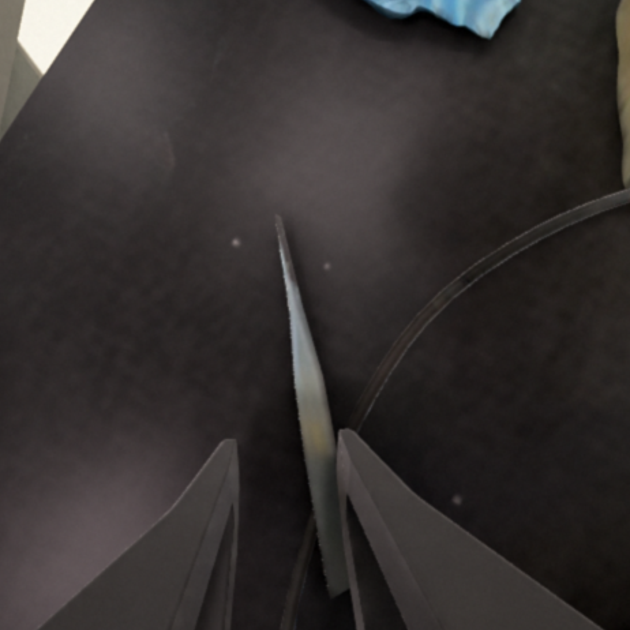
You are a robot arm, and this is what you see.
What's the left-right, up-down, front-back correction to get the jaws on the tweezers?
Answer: 7 mm right, 9 mm up, 17 mm forward
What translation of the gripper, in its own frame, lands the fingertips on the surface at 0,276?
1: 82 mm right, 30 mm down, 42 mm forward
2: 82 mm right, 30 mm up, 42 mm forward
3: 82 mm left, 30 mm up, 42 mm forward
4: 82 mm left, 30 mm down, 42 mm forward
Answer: 3
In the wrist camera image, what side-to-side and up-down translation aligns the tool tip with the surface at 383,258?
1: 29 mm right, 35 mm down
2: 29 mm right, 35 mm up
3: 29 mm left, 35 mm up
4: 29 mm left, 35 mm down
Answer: 2
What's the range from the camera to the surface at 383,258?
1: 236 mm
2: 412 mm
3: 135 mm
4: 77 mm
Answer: 3
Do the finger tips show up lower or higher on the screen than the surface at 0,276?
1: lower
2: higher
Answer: 1
